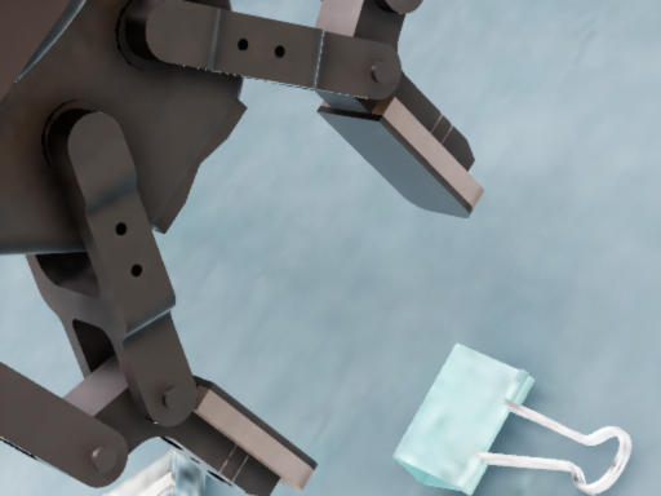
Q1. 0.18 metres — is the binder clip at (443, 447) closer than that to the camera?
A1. No.

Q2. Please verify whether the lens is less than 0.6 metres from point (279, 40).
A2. Yes.

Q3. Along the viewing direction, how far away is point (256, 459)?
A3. 0.399 metres.

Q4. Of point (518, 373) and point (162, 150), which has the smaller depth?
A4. Point (162, 150).

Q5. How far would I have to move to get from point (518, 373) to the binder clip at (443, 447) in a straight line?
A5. 0.024 metres.

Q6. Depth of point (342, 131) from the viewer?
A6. 0.419 metres.

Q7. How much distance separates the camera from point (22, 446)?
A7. 0.359 metres.

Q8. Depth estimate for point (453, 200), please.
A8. 0.419 metres.

